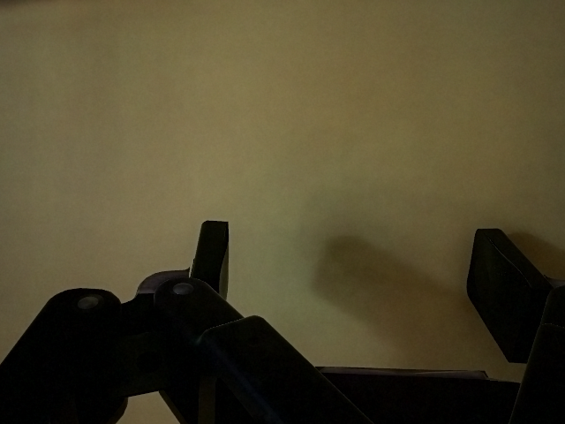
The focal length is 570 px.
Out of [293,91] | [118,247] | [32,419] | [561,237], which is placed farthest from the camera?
[118,247]

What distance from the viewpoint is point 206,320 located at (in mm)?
108

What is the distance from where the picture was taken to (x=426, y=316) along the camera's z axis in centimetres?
17.7

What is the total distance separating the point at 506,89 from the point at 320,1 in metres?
0.067

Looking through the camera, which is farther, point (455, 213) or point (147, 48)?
point (147, 48)

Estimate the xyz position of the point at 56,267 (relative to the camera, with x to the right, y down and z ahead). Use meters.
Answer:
(-0.090, 0.022, 0.223)

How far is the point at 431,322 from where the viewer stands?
0.578ft

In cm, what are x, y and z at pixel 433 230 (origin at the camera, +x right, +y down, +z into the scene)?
(4.7, 0.6, 17.7)

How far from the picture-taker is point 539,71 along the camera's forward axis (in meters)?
0.169

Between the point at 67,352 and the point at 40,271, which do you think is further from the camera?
the point at 40,271

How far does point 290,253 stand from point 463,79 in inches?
3.06

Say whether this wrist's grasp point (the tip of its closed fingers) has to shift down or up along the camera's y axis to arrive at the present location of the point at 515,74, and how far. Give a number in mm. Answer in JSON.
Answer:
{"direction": "up", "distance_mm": 51}

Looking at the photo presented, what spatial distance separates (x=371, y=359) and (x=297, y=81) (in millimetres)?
95

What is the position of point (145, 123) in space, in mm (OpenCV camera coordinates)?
(-52, -33, 213)

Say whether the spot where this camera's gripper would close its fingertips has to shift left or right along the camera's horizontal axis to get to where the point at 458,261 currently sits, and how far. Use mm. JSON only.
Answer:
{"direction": "right", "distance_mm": 34}

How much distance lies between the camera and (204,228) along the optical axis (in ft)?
0.504

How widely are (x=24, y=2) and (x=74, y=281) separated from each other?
118 millimetres

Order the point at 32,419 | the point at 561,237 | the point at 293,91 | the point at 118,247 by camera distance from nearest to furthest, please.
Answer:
the point at 32,419 < the point at 561,237 < the point at 293,91 < the point at 118,247

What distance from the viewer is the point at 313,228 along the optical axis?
19.0 centimetres

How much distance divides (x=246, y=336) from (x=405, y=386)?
1.10 inches

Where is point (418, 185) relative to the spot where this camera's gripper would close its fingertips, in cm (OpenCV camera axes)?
(2.3, -1.8, 0.6)

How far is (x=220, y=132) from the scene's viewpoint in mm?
202

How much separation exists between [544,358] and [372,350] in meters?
0.091

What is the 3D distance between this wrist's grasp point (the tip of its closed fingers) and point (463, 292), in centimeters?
3.8

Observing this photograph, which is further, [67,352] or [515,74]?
[515,74]

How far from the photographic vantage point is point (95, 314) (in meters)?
0.109

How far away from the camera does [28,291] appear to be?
22.7 cm
